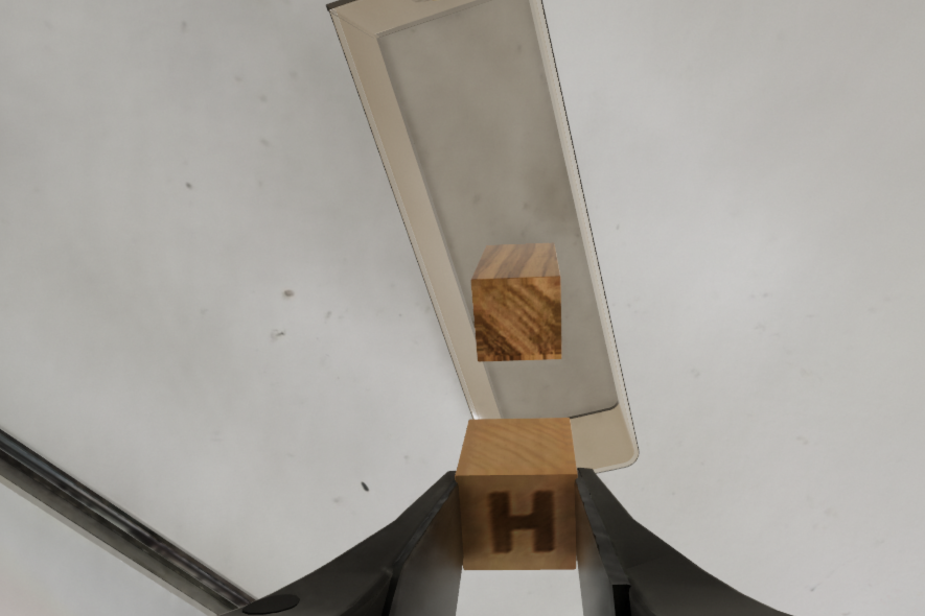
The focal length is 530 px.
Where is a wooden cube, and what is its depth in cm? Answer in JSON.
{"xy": [522, 527], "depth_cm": 13.3}
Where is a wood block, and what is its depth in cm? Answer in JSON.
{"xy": [501, 275], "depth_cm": 17.5}
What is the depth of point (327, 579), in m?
0.078
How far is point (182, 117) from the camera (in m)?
0.264
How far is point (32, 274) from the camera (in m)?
0.299
